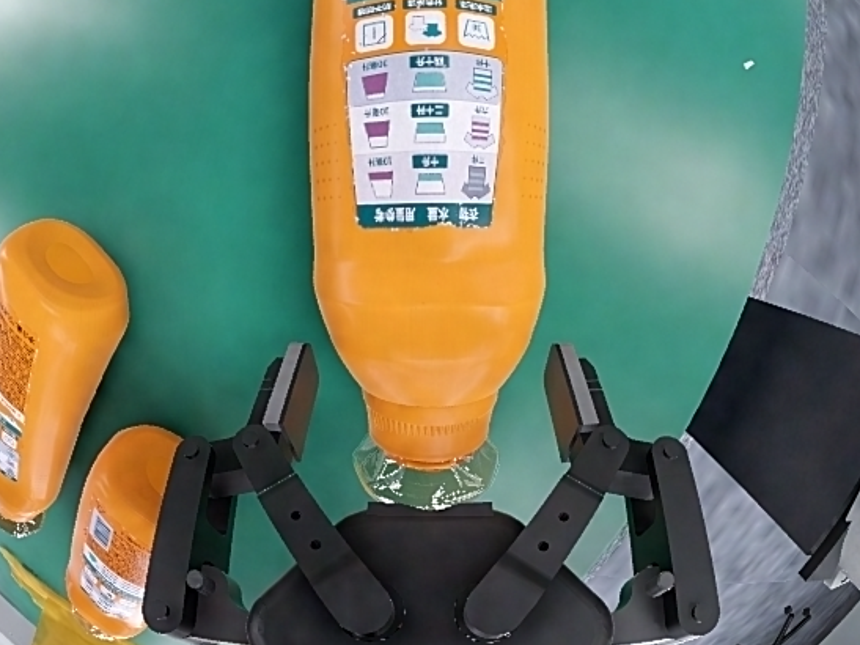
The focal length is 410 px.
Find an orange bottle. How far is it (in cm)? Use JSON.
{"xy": [466, 233], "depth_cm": 12.3}
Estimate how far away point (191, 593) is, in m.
0.068
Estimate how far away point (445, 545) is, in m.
0.083
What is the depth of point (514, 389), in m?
0.197
